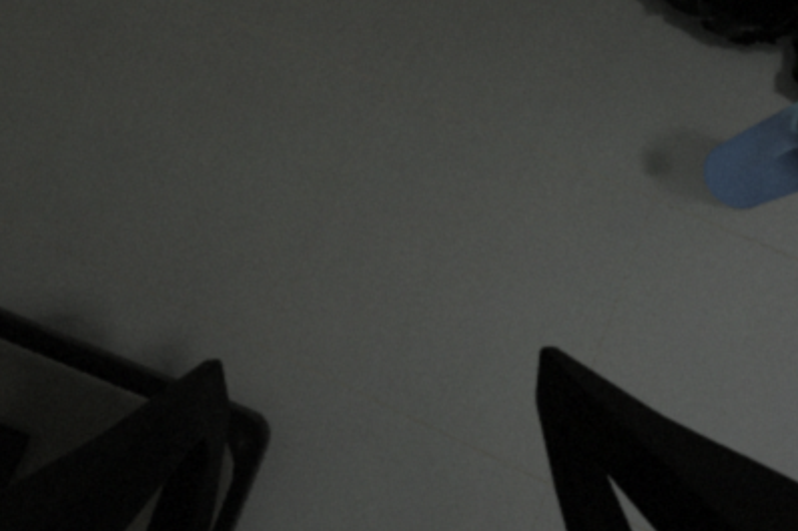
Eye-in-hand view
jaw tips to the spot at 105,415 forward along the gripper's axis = 9 inches
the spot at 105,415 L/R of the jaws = left
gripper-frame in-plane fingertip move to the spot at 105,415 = 8 inches to the left, 9 inches down
